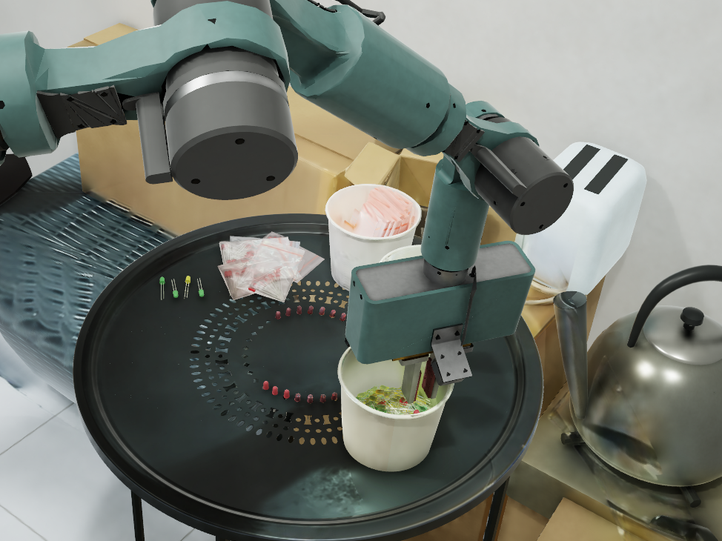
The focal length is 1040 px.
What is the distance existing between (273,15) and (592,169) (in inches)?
34.48

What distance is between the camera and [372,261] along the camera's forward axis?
3.701 ft

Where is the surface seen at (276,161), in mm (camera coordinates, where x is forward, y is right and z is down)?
(485, -40, -51)

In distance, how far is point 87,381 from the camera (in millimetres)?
1010

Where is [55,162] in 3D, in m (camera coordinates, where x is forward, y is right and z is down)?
(2.134, -0.629, -0.222)

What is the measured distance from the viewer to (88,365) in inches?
40.46

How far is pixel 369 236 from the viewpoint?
1.143 meters

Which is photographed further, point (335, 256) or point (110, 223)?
point (110, 223)

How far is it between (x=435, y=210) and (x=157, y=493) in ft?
1.162

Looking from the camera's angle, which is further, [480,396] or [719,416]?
[719,416]

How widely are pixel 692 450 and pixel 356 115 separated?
0.813 metres

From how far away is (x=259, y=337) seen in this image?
43.16 inches

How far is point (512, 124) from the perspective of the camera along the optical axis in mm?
736

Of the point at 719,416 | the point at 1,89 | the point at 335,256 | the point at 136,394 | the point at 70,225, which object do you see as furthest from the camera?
the point at 70,225

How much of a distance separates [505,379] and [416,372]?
180mm

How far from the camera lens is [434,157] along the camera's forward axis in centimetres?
140.9

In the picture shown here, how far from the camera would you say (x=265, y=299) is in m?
1.146

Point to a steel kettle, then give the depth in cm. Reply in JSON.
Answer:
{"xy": [637, 398], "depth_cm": 125.6}
